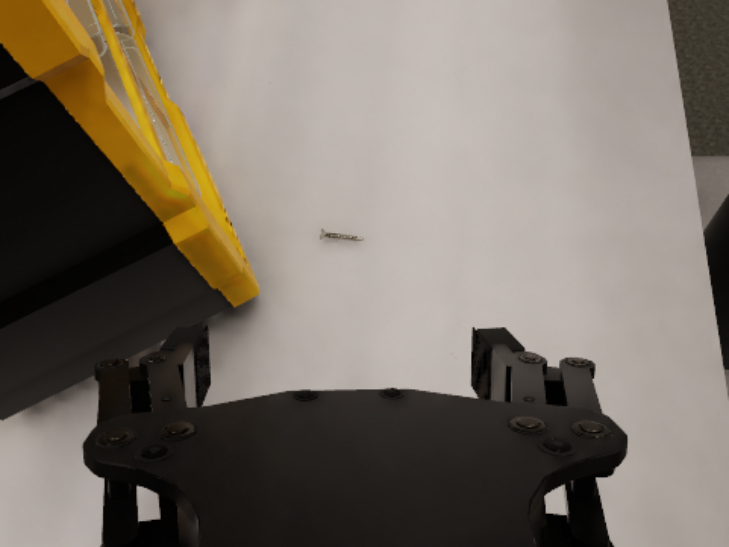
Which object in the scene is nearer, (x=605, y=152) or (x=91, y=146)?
(x=91, y=146)

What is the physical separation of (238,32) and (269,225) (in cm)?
16.5

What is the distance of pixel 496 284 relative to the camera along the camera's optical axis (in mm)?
362

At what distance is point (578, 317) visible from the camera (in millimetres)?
349

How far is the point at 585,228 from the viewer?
0.368 meters

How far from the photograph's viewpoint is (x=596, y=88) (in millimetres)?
404

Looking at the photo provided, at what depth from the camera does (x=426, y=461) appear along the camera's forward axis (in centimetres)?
10.4

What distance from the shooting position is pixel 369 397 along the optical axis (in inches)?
4.95

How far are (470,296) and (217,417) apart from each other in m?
0.258

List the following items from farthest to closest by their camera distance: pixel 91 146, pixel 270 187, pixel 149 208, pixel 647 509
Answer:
pixel 270 187
pixel 647 509
pixel 149 208
pixel 91 146

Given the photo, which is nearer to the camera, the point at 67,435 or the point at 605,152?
the point at 67,435

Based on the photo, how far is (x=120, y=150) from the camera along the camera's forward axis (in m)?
0.224

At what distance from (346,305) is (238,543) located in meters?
0.285

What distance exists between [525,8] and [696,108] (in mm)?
978

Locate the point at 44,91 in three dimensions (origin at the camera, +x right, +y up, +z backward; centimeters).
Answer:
(-9.7, 5.5, -19.2)

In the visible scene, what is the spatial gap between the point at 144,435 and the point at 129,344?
9.70 inches

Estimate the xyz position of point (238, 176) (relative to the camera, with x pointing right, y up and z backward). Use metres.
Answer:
(-0.081, 0.062, -0.414)

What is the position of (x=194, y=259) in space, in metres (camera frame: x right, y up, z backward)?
(-0.076, 0.006, -0.288)

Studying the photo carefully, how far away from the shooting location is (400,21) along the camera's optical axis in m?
0.448

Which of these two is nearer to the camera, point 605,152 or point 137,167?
point 137,167

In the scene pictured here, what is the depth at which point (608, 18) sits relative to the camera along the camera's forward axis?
42.4cm

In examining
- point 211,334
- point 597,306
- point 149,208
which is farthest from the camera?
point 211,334

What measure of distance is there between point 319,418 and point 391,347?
0.239 metres
